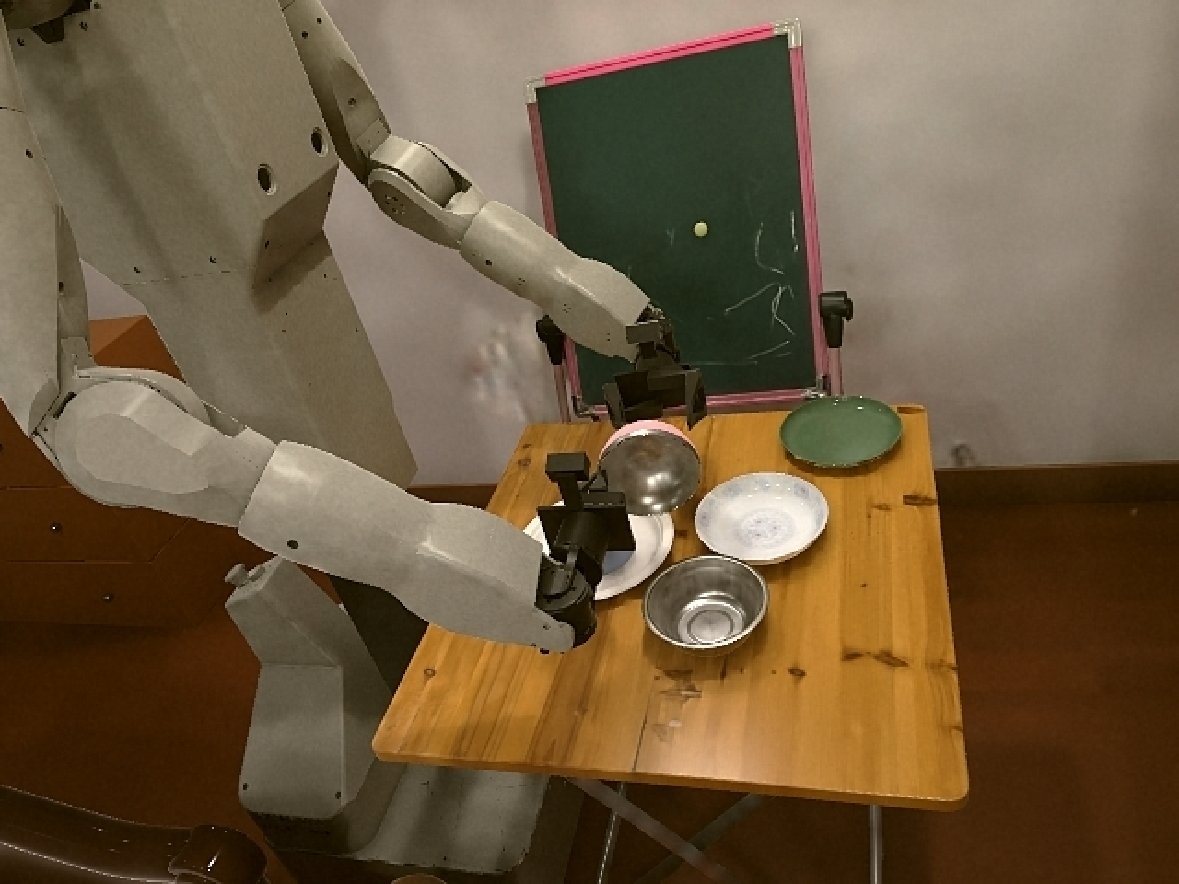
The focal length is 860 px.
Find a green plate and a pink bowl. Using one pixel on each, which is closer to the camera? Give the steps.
Green plate: pixel (839, 442), depth ≈ 130.1 cm
Pink bowl: pixel (647, 468), depth ≈ 107.6 cm
Depths: 107.6 < 130.1
Answer: pink bowl
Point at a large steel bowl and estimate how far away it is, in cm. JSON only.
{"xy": [680, 603], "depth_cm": 110.5}
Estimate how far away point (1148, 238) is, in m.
1.655
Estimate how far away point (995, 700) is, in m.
1.664
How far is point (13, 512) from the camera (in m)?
2.244
